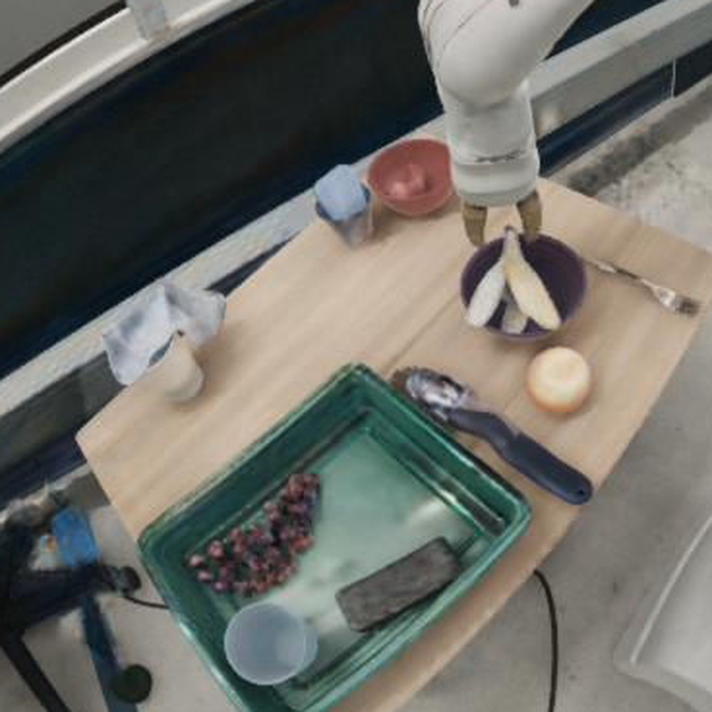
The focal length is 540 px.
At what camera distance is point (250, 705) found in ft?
1.476

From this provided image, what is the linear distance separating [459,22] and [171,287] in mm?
516

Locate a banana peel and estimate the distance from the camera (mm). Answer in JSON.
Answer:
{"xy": [531, 293], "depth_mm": 613}

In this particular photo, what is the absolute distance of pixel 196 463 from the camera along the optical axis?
694 mm

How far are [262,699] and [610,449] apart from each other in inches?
17.65

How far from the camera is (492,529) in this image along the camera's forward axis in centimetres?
54.7

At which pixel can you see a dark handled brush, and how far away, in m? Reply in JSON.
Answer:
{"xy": [436, 397], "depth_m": 0.601}

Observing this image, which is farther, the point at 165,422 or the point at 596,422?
the point at 165,422

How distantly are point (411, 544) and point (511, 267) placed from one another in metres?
0.344

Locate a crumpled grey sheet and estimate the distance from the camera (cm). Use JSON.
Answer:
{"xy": [167, 304], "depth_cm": 69.0}

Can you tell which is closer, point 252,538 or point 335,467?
point 252,538

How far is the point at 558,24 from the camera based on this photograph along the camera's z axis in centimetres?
31.4

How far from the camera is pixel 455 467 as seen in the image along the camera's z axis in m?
0.562

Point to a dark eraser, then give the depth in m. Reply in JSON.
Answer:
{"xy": [430, 560], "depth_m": 0.518}

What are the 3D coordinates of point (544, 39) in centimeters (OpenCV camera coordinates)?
(13.8, -22.1, 32.5)

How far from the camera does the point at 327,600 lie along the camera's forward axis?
0.553m

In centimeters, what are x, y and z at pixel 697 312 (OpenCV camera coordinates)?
(43.2, -3.8, 59.6)

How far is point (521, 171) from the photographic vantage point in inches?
18.59

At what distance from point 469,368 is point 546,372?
0.118 meters

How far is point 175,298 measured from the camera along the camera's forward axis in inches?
27.73
